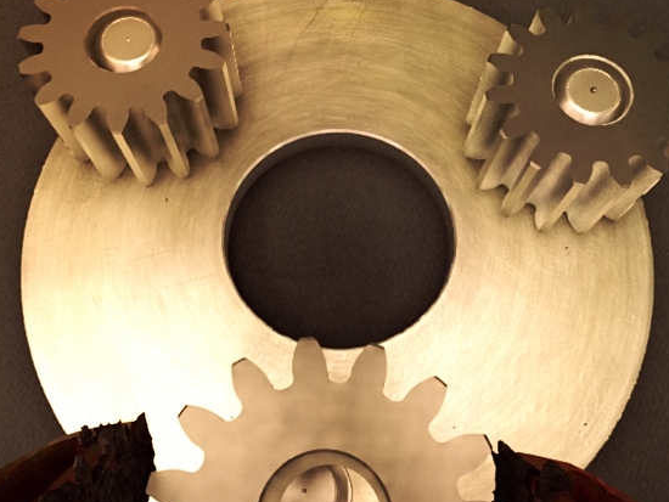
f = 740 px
Let me know the depth of the point at [521, 150]. I need it in mm. Answer in JSON.
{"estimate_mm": 148}
I need the actual distance from the point at [597, 208] to the point at [211, 295], not the on-screen one. I need it in mm. Answer in JSON.
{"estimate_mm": 81}
Find the distance between the point at [305, 323] and the camera. I need it in mm. Answer in JSON.
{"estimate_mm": 164}
Estimate the distance between the camera and the point at [668, 419]. I need it in mm. Answer in JSON.
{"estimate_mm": 158}
From the camera, how far is the point at [60, 20] in mm? Answer in JSON.
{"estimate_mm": 148}
The point at [575, 117] — depth in mm? Answer in JSON.
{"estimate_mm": 144}
Let me know the depth of the point at [211, 295]. I need it in mm. Answer in JSON.
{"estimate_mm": 157}
